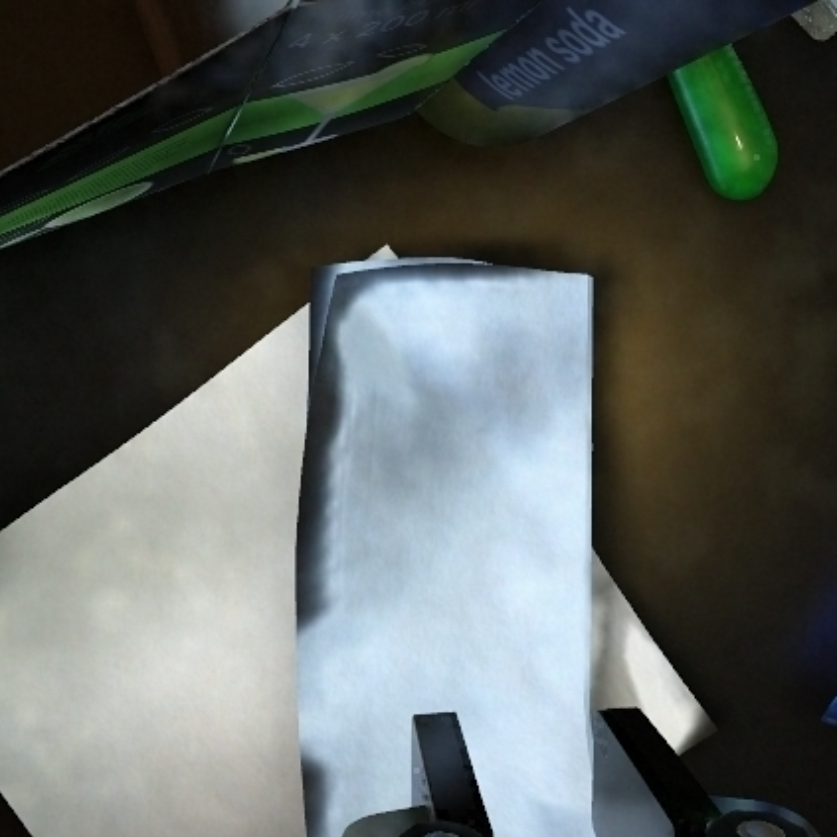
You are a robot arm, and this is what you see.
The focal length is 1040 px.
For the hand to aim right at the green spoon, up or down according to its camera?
up

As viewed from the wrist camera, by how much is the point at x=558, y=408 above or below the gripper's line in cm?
4.4 up

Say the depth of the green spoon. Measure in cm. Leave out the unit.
27.8

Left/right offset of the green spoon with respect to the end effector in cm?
8.0 right

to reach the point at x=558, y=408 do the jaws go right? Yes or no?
Yes

